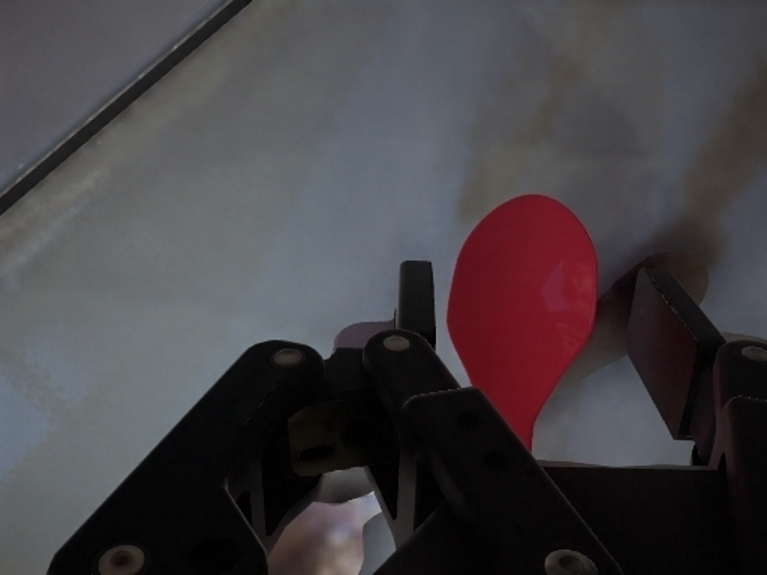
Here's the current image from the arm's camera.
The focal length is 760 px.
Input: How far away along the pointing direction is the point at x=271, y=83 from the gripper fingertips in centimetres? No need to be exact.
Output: 1 cm
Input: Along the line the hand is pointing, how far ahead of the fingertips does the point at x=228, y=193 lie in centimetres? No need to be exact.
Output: 1 cm
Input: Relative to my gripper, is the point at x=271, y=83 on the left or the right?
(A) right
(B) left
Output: B
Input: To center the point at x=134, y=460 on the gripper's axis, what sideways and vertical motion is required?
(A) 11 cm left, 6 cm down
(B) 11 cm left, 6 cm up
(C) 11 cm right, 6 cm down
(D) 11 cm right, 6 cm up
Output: A
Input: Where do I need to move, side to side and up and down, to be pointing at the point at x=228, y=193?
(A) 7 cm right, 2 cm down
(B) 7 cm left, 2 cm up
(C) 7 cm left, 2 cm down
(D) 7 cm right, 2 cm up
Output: B
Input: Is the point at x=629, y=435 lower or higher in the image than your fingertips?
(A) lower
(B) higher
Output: A
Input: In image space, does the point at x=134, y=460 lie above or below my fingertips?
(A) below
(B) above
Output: A
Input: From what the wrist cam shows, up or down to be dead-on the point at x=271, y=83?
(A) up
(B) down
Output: A
